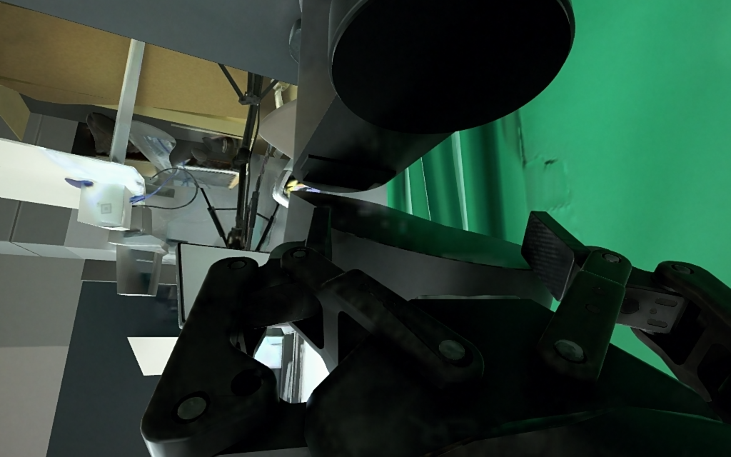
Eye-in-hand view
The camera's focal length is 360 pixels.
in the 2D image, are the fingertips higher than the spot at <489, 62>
no

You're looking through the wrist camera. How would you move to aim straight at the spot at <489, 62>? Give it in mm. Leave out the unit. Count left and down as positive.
[-45, -64]

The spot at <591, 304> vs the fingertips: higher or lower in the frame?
lower

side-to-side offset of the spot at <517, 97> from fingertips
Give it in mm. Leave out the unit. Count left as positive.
-74

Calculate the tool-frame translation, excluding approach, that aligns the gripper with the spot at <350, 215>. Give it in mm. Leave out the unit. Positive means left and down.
[+36, +25]

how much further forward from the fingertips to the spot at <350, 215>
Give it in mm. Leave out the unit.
56

